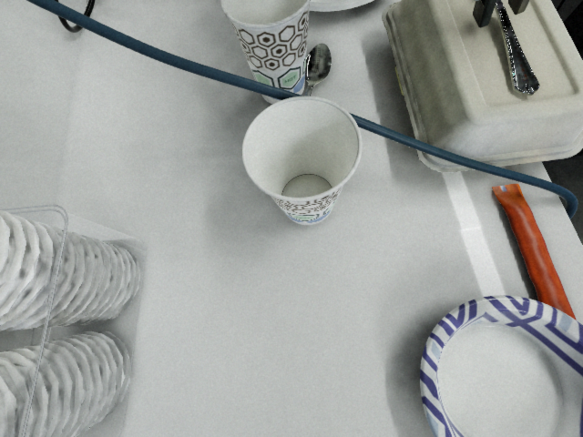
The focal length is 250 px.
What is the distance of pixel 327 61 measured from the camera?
0.338m

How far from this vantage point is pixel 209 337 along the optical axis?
0.865 feet

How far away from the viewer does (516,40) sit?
229 mm

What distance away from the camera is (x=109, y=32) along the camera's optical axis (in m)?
0.177

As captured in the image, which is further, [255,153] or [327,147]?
[327,147]

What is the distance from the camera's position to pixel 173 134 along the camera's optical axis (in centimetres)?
34.5

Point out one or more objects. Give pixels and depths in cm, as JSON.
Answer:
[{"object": "metal spoon", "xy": [321, 56], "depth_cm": 34.1}, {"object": "patterned paper cup", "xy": [306, 177], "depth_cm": 29.3}, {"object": "orange stick pack", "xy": [540, 280], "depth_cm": 23.3}]

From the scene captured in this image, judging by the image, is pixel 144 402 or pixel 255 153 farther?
pixel 144 402

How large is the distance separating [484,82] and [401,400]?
0.299 meters

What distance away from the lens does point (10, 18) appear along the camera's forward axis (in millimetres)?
318

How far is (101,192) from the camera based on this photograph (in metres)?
0.331

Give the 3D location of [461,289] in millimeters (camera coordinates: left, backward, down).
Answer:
(-168, -248, 71)

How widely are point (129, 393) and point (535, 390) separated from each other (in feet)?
1.247

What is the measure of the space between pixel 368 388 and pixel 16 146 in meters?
0.476

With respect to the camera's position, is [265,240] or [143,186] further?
[143,186]

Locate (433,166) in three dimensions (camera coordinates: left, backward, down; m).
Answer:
(-0.144, -0.255, -0.053)

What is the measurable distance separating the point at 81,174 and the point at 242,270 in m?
0.270

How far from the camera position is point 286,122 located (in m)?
0.216
